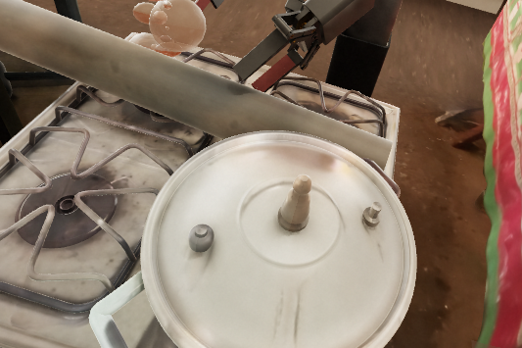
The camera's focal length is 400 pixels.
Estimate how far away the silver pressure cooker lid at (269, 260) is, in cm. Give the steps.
True span ≈ 23.8 cm
Opposite edges: (141, 260), (416, 260)
Span in the image = 416 − 141 = 275 px
Depth = focal length × true span / span in the image = 400 × 23.8 / 275 = 34.6 cm
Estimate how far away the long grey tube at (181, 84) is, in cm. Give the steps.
True span ≈ 7.8 cm
Opposite edges: (169, 117), (189, 63)
Span in the image = √((189 − 169)² + (117 − 63)²) = 58 px
Depth = focal length × true span / span in the image = 400 × 7.8 / 58 = 53.8 cm
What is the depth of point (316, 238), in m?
0.345
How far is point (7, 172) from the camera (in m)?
0.513
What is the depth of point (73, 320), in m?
0.410
